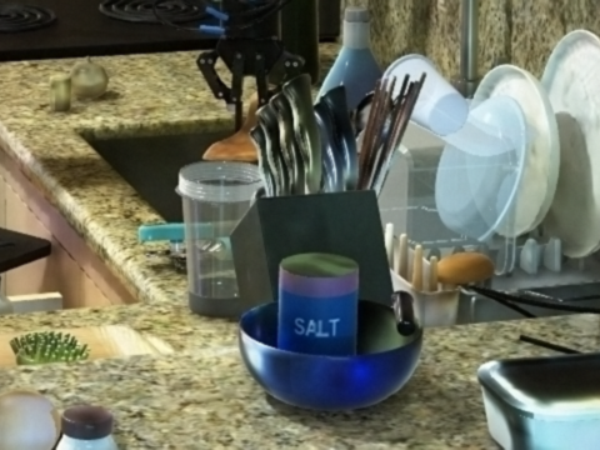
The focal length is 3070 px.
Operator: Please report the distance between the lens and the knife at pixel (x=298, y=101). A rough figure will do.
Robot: 3.1m
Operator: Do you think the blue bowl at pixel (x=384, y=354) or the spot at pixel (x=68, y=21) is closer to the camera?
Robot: the blue bowl at pixel (x=384, y=354)
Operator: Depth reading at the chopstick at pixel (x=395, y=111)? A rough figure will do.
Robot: 3.3m
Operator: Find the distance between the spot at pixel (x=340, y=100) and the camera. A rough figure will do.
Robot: 3.2m
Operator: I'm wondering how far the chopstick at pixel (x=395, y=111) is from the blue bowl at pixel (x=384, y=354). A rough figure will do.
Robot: 0.6m
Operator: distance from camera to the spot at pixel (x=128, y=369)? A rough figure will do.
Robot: 2.9m
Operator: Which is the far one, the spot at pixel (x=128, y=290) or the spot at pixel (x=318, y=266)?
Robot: the spot at pixel (x=128, y=290)
